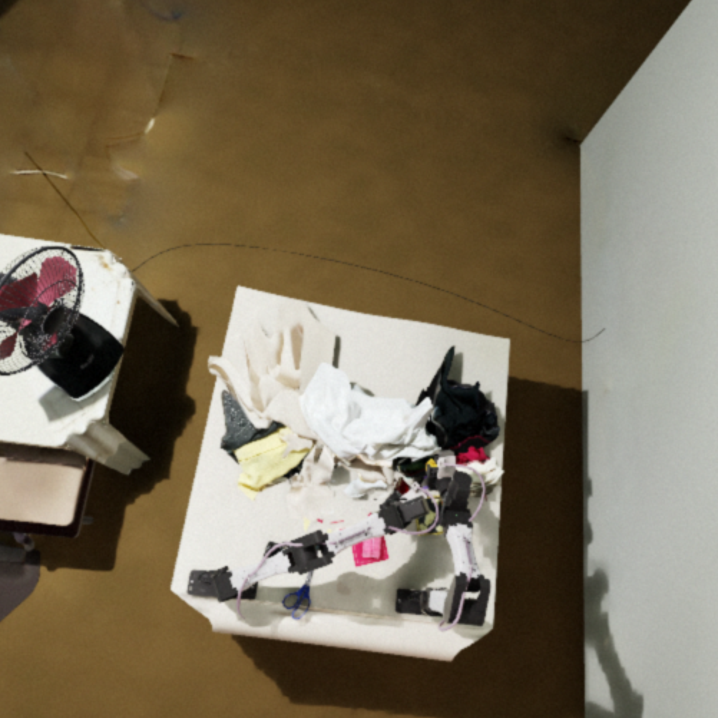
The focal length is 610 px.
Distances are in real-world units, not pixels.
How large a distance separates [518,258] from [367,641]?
2042mm

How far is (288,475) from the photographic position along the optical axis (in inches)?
75.68

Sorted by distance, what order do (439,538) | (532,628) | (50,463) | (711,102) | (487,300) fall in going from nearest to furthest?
(439,538) < (50,463) < (711,102) < (532,628) < (487,300)

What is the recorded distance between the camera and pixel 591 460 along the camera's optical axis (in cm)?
279.0

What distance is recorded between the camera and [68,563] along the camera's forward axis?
2.45 metres

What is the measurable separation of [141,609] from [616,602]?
6.223 feet

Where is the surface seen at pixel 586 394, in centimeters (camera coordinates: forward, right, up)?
(292.0, 109.8, -17.3)

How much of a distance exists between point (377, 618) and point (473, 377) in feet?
2.77

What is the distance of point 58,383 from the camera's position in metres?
1.95

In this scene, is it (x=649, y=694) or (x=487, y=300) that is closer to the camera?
(x=649, y=694)

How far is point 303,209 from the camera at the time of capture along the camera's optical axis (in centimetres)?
305.3

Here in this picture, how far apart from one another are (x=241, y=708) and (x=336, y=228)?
2.14 meters

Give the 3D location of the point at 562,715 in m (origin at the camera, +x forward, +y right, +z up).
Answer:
(2.529, 0.851, -1.491)

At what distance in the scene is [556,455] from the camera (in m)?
2.86

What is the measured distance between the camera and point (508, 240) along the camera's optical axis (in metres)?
3.17

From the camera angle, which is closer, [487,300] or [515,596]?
[515,596]

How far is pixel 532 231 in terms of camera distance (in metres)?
3.20

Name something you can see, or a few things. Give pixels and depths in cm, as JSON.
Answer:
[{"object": "white garment", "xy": [396, 430], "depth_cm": 181.4}, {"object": "yellow fabric", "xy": [265, 460], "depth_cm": 186.9}, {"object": "black glitter fabric", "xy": [234, 437], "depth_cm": 185.3}]
